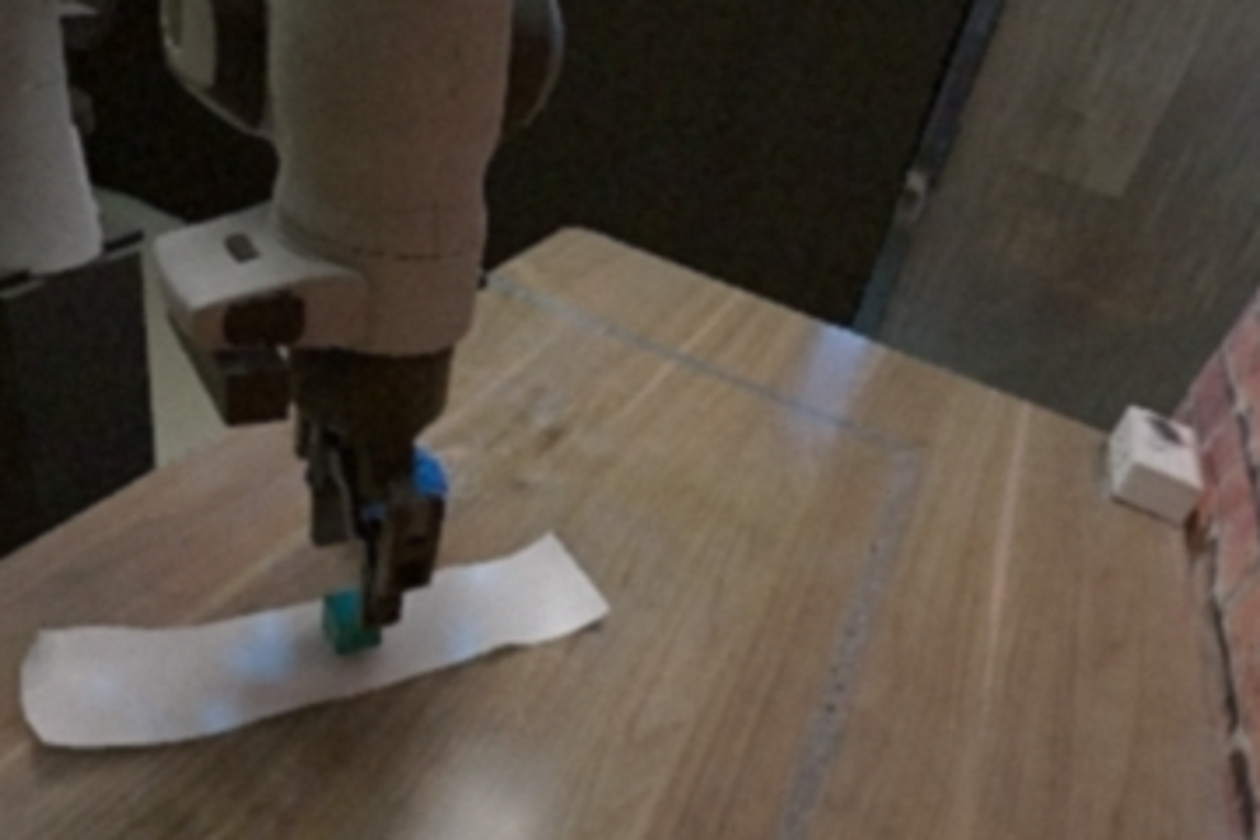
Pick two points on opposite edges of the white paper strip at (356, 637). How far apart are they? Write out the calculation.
True size ≈ 31.7 cm
Edges: (21, 702), (597, 591)
Size in pixels = √((597 - 21)² + (702 - 591)²) = 587 px
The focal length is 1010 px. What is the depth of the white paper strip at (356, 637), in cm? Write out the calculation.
Depth = focal length · true size / size in pixels = 1010 · 31.7 / 587 = 54.5 cm
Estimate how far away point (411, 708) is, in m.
0.56
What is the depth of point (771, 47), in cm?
209.3
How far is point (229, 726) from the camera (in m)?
0.52
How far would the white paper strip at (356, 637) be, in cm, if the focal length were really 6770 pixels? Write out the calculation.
Depth = focal length · true size / size in pixels = 6770 · 31.7 / 587 = 365.6 cm
